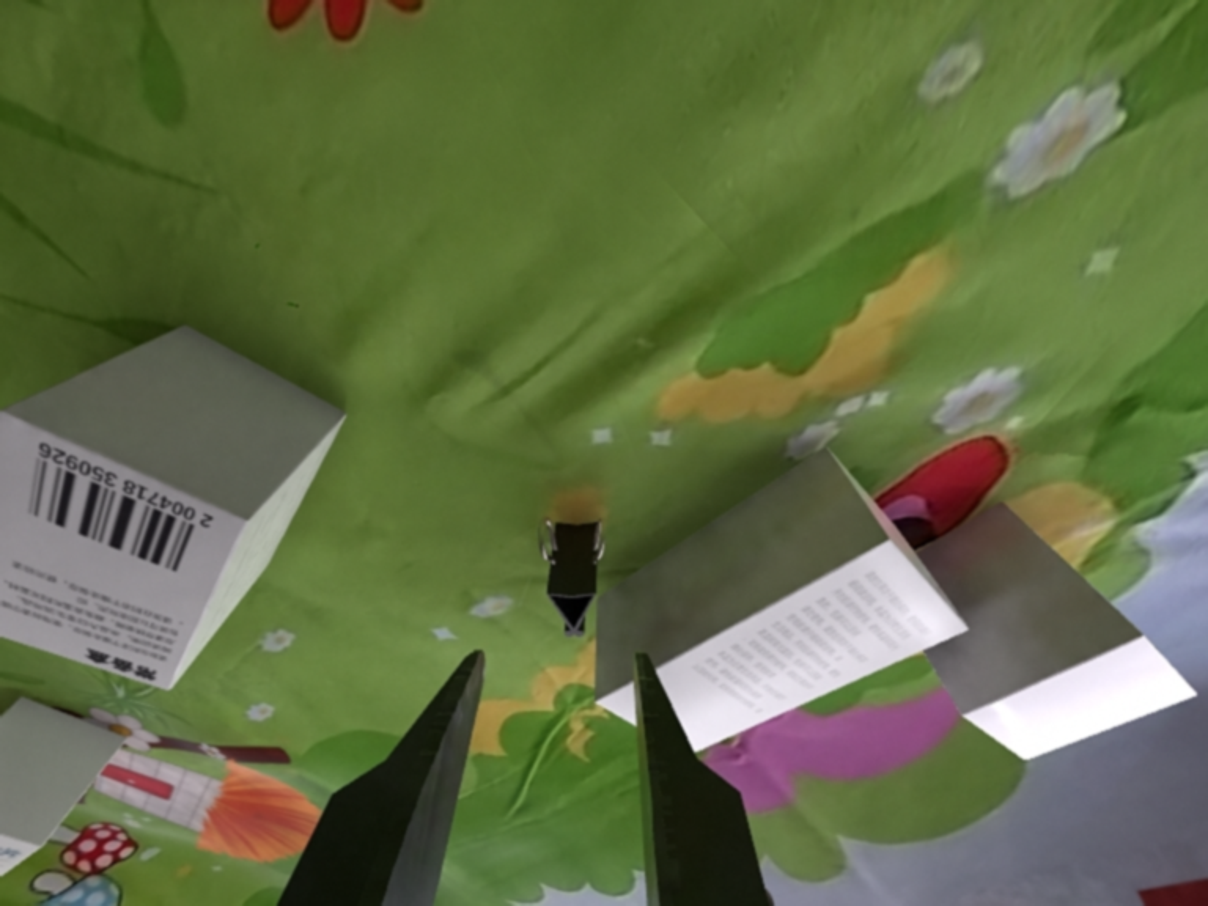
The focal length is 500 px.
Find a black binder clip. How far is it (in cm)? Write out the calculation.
Location: (565, 559)
Opposite edges: (571, 524), (571, 637)
Apparent size = 637 - 524 = 113 px
True size ≈ 3.0 cm
Depth = focal length × true size / apparent size = 500 × 3.0 / 113 = 13.3 cm
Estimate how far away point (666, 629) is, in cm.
12.7
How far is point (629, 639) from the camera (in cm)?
13.4
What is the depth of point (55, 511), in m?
0.087
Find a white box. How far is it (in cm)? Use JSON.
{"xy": [195, 489], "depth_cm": 8.7}
